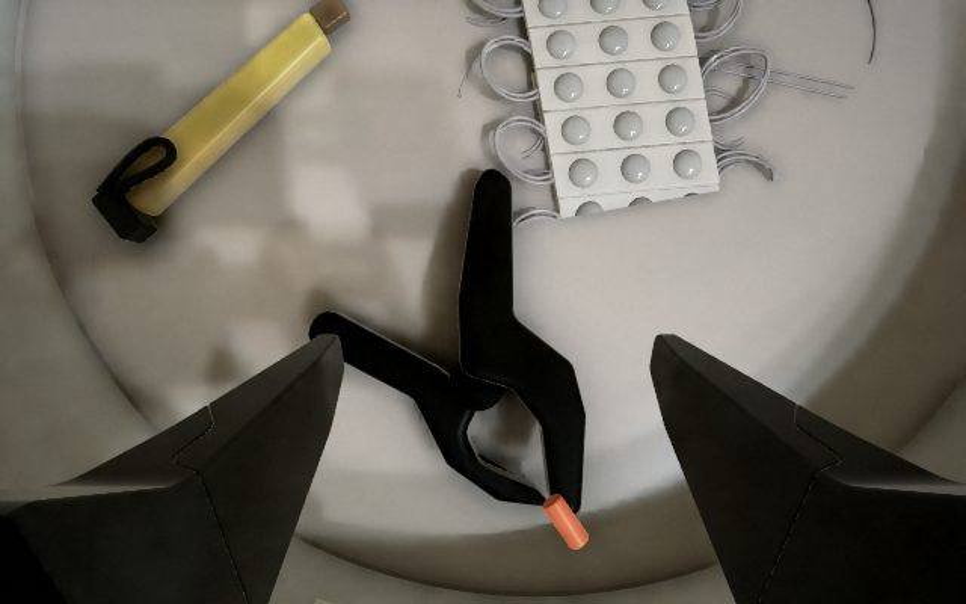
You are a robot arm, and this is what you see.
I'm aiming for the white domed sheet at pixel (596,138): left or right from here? right
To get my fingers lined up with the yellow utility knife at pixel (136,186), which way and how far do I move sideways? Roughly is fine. left 16 centimeters
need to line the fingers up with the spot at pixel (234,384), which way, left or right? left
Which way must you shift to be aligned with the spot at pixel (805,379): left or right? right
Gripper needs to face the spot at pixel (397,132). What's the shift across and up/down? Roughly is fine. left 4 centimeters, up 2 centimeters
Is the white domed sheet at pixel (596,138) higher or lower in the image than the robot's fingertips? higher
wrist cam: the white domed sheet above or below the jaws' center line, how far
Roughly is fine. up 2 centimeters
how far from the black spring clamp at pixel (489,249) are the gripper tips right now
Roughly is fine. 10 centimeters
